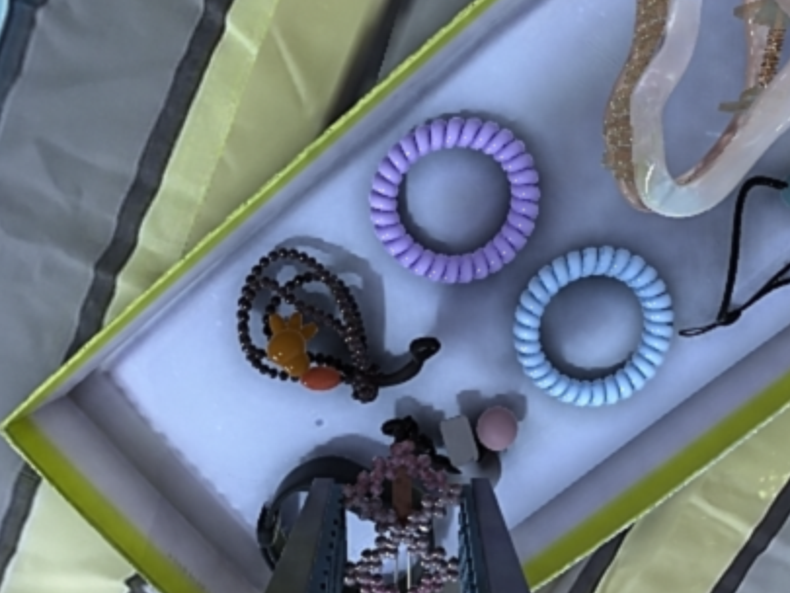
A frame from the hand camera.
Q: Which is further into the scene, the pink beaded accessory or the blue coil hair tie at column 652, row 330? Answer in a sentence.
A: I'd go with the blue coil hair tie.
Q: the blue coil hair tie at column 652, row 330, width
Answer in a sentence.
A: That'd be about 2.1 inches.
Q: width of the purple coil hair tie at column 441, row 268? Tell me briefly.
A: Somewhere near 2.2 inches.
